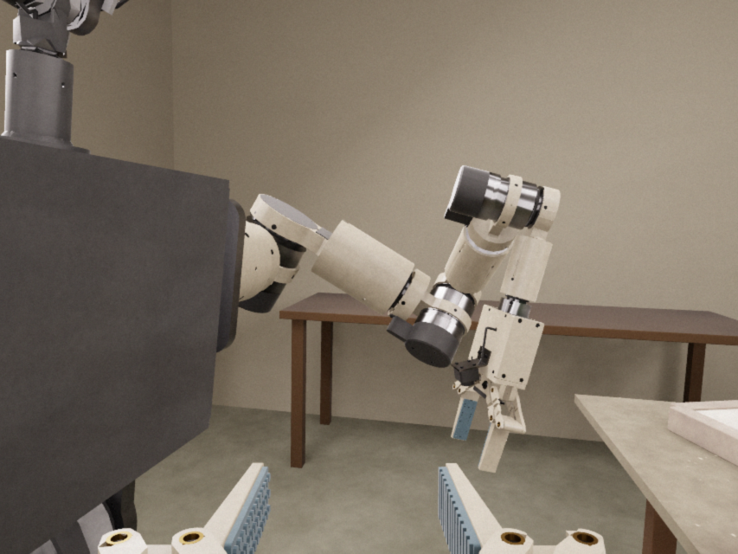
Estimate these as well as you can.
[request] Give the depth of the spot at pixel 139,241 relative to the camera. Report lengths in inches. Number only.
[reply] 15.0
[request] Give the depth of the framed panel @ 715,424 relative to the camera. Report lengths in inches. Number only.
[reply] 36.0
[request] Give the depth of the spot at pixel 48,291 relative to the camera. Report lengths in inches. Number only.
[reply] 12.0
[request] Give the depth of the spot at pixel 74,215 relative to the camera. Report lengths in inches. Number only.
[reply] 12.5
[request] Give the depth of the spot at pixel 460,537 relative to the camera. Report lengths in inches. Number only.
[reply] 5.8
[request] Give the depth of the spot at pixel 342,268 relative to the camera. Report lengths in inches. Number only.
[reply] 29.3
